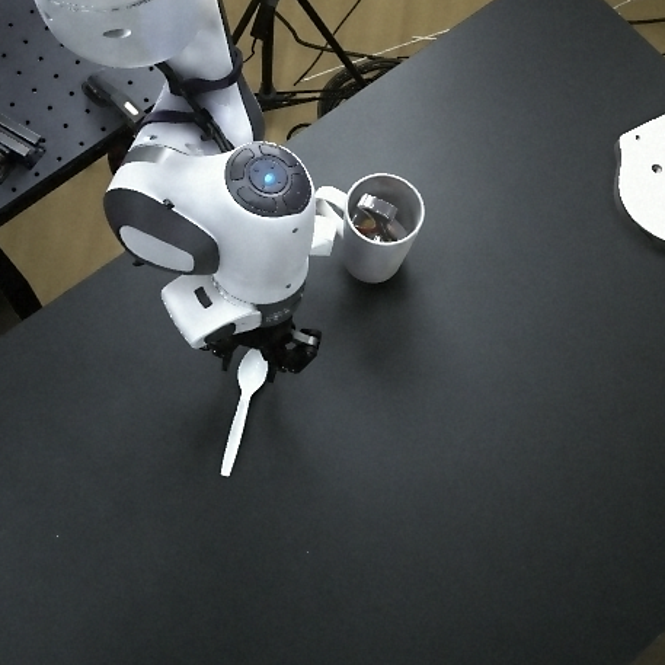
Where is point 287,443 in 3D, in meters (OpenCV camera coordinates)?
(-0.050, 0.121, 1.088)

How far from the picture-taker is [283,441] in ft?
3.57

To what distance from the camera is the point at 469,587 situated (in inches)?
41.44

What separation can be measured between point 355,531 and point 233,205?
44.0 centimetres

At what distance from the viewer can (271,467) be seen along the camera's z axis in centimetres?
107.8

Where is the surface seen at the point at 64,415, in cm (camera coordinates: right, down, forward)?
(-29.3, 9.0, 108.1)

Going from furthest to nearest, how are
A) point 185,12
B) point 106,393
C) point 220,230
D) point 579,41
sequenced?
point 579,41, point 106,393, point 220,230, point 185,12

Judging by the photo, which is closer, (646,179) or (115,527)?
(115,527)

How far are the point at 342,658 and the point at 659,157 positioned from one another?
697mm

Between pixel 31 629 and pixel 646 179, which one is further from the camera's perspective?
pixel 646 179

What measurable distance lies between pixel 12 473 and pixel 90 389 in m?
0.12

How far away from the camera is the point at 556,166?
1223mm

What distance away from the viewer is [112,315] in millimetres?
1121

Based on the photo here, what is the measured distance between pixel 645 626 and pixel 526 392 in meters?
0.27

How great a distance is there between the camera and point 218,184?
0.77m

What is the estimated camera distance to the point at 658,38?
7.227 feet

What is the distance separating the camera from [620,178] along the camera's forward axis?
1.20 metres
